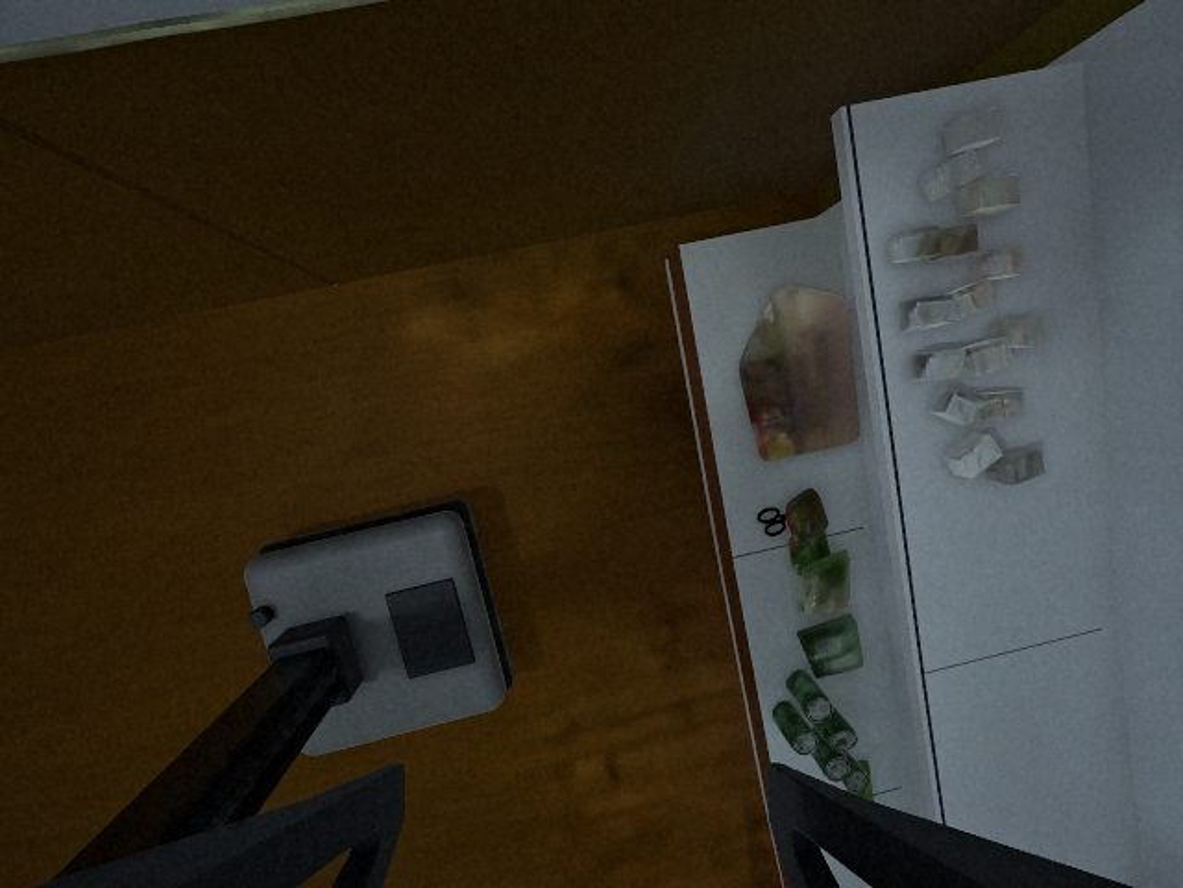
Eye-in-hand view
**Question:** What's the minimum gripper opening that fits around the pinkish-brown snack bag at <814, 350> in mm?
**Answer:** 262 mm

**Question:** Give me the longest visible dimension of the pinkish-brown snack bag at <814, 350>. In mm, please.
**Answer:** 373 mm

**Question:** How far is the pinkish-brown snack bag at <814, 350> from where the picture was taken in mm?
**Answer:** 1121 mm

